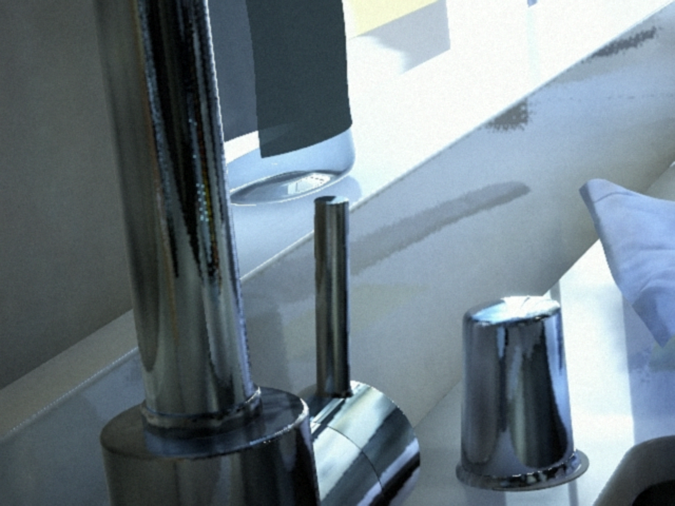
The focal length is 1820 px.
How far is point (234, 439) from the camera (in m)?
0.441
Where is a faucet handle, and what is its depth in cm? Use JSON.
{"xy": [351, 410], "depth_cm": 52.9}
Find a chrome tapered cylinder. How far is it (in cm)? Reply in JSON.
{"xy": [537, 425], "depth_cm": 67.8}
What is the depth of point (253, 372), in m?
0.618
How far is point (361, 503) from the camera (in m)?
0.499
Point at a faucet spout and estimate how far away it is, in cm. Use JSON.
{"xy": [145, 121], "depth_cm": 42.7}
